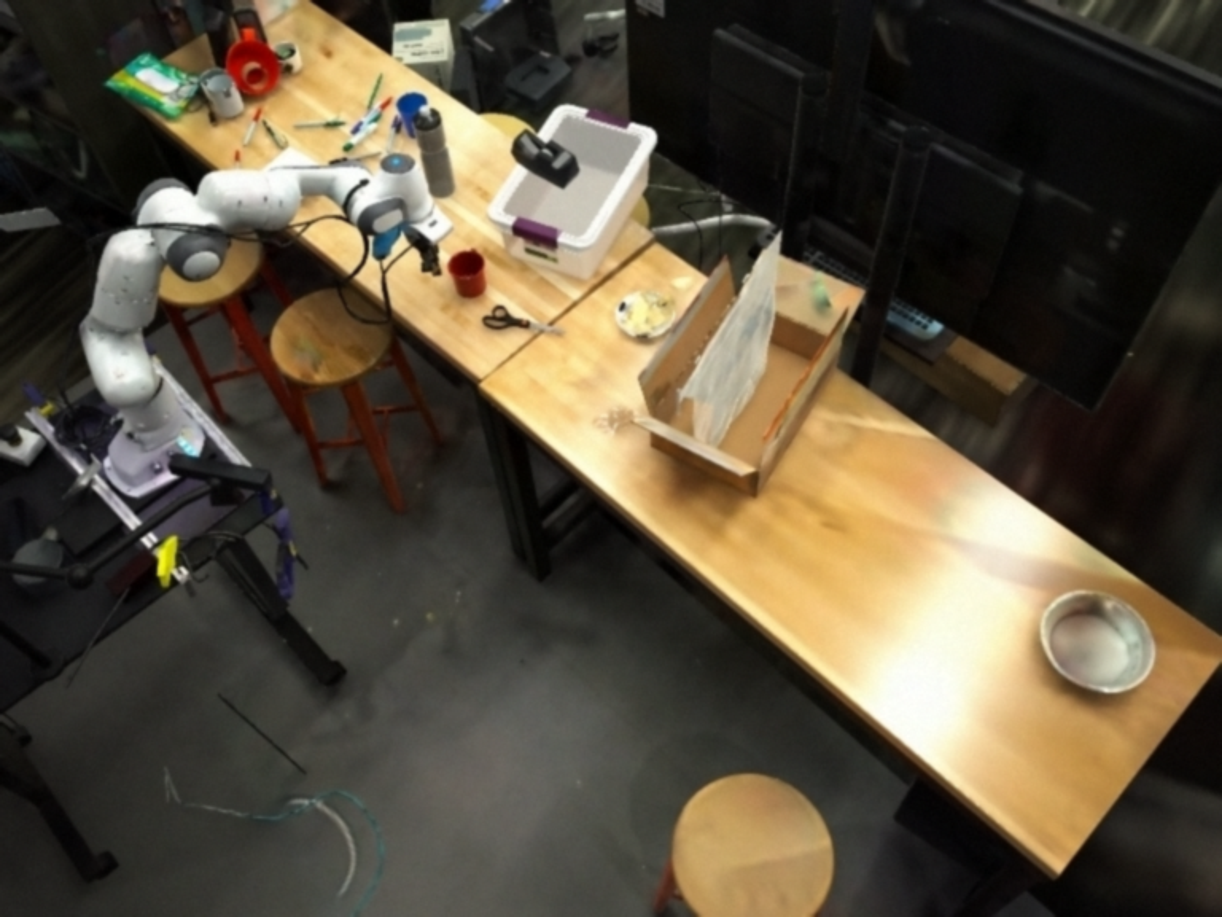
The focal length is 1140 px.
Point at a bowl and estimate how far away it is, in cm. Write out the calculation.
Position in the image: (1108, 640)
Edges: (1040, 641), (1153, 641)
Span in pixels = 1153 - 1040 = 113 px
Actual span ≈ 21.0 cm
Depth = focal length · actual span / span in pixels = 1140 · 21.0 / 113 = 211.9 cm
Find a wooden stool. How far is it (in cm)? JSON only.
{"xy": [247, 269], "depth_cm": 321.1}
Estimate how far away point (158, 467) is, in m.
2.47
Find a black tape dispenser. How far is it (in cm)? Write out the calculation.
Position in the image: (532, 150)
Edges: (514, 141), (577, 175)
Span in pixels = √((577 - 514)² + (175 - 141)²) = 72 px
Actual span ≈ 16.8 cm
Depth = focal length · actual span / span in pixels = 1140 · 16.8 / 72 = 266.0 cm
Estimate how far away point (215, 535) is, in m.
2.47
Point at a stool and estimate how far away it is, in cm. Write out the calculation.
Position in the image: (735, 828)
Edges: (671, 845), (832, 845)
Span in pixels = 832 - 671 = 161 px
Actual span ≈ 32.7 cm
Depth = focal length · actual span / span in pixels = 1140 · 32.7 / 161 = 231.5 cm
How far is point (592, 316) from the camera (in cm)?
268.2
